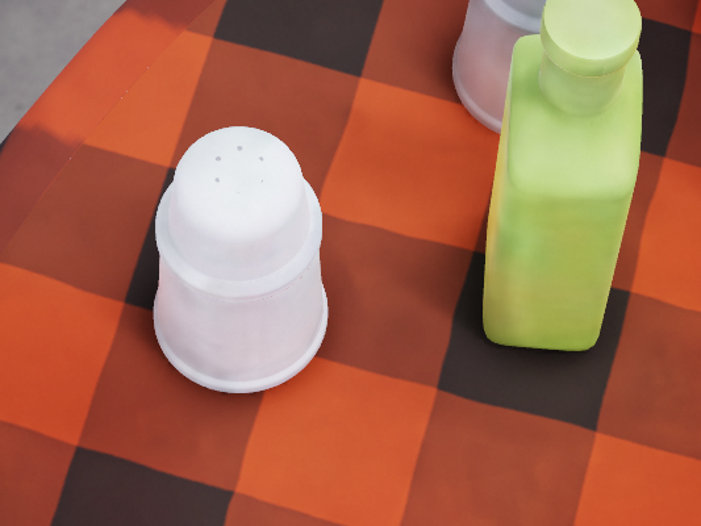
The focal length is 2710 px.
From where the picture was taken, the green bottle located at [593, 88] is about 23.0 inches away.
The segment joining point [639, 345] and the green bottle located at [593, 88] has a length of 4.3 inches.
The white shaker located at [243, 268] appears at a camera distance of 24.3 inches.
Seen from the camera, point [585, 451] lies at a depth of 25.9 inches.
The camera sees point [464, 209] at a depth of 27.1 inches.
